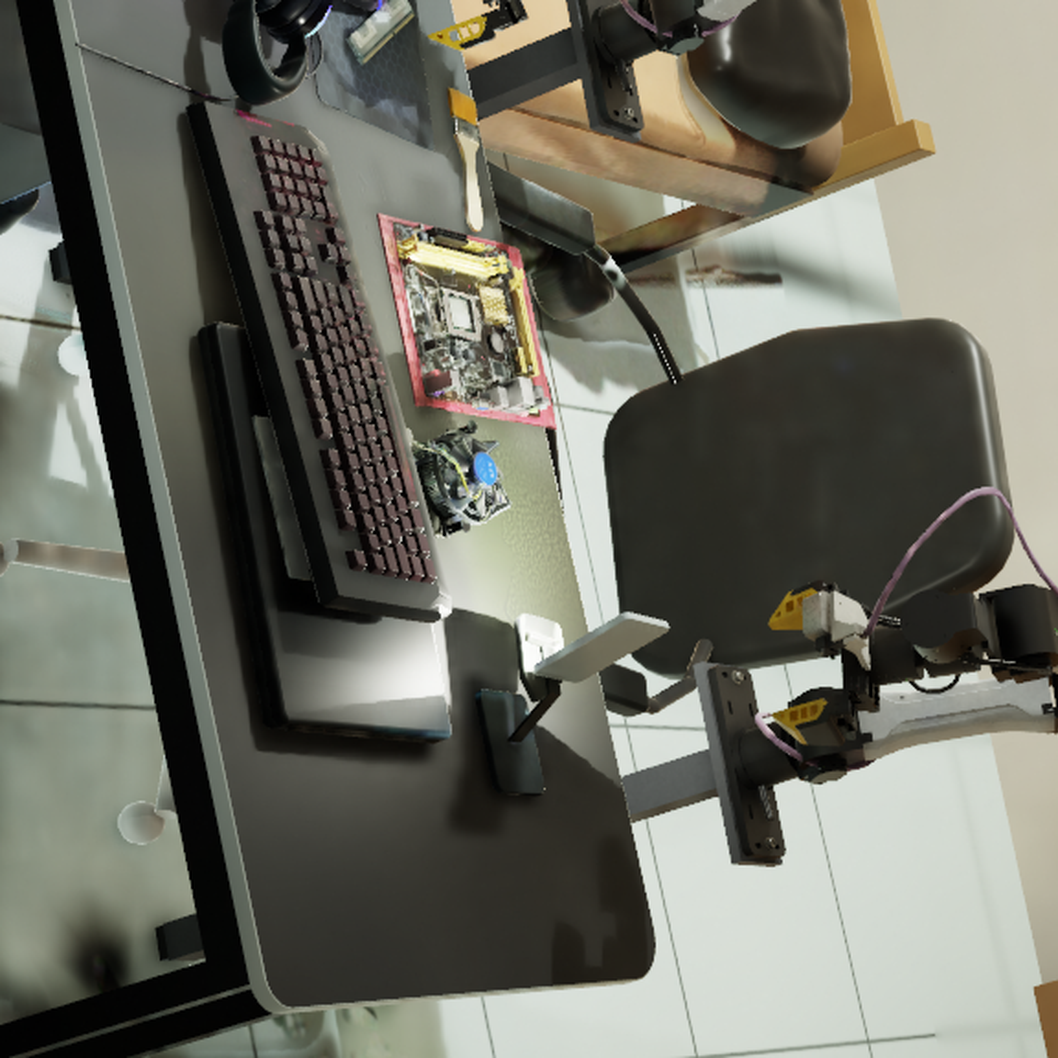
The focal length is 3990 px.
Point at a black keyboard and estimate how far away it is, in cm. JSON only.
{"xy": [371, 485], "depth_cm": 355.9}
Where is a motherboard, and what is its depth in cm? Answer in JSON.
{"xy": [452, 351], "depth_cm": 384.1}
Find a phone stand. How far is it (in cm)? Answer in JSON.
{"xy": [504, 715], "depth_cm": 373.7}
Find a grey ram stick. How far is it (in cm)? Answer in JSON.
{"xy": [390, 17], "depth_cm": 392.1}
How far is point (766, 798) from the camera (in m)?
4.05
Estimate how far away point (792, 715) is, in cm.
379.2
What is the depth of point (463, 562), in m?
3.77
